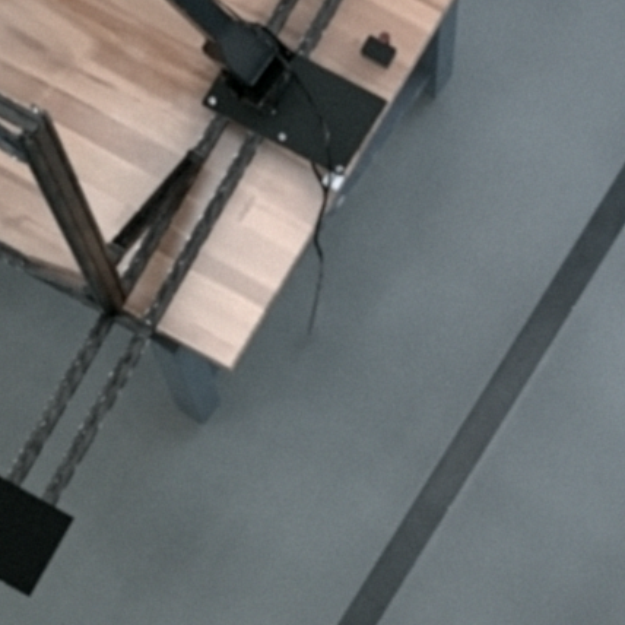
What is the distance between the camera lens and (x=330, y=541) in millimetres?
5069

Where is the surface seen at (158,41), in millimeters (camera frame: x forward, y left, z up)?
(4423, 210, 370)

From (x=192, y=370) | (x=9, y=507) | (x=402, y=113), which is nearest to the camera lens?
(x=9, y=507)

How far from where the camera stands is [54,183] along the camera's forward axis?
3.55m

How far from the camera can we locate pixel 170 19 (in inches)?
174.33

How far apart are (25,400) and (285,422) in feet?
1.35

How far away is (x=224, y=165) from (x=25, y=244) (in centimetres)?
28.9

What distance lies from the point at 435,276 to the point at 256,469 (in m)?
0.42

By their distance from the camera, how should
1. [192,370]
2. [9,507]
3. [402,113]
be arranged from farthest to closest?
1. [402,113]
2. [192,370]
3. [9,507]

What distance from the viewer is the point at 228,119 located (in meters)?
4.38

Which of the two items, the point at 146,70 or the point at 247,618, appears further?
the point at 247,618

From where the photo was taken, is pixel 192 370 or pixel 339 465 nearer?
pixel 192 370

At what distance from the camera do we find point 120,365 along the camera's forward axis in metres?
4.33

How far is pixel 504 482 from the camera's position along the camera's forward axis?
199.93 inches

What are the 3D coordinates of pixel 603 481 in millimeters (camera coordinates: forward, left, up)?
(5075, -455, -264)

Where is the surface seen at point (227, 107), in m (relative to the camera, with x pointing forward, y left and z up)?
(4.380, 0.115, 0.277)

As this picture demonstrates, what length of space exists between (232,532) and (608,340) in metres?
0.66

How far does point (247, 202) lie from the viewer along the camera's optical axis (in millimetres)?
4382

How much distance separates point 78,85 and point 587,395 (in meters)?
1.11

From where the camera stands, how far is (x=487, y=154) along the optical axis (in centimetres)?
516.9

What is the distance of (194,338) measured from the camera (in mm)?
4352

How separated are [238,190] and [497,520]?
0.93m

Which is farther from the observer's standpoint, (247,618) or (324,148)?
(247,618)
